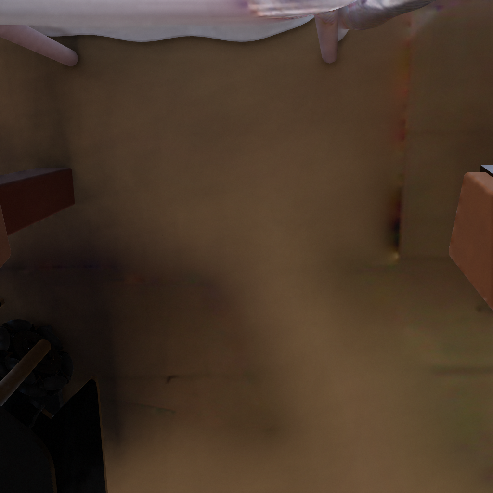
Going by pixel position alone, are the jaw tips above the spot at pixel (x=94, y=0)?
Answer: No.
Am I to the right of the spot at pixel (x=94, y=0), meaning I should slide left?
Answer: yes
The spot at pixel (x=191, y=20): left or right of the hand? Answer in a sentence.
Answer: To grasp the spot at pixel (x=191, y=20), the jaws have to slide left.
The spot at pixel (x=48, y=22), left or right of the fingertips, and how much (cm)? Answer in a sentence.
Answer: With respect to the gripper tips, the lateral displacement of the spot at pixel (x=48, y=22) is 15.7 centimeters to the left.
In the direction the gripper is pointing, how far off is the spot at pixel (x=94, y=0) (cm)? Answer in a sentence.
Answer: Looking down the gripper's axis, the fingertips are behind the spot at pixel (x=94, y=0) by 32.6 centimeters.
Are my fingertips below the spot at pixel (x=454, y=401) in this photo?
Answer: No.
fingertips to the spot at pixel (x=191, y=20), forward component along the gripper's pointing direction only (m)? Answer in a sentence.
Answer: Projected onto the approach axis, the distance from the fingertips to the spot at pixel (x=191, y=20) comes to 0.382 meters.
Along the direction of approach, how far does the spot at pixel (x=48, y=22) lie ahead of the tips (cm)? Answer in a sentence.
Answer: The forward distance from the fingertips along the gripper's pointing direction to the spot at pixel (x=48, y=22) is 39.4 centimeters.
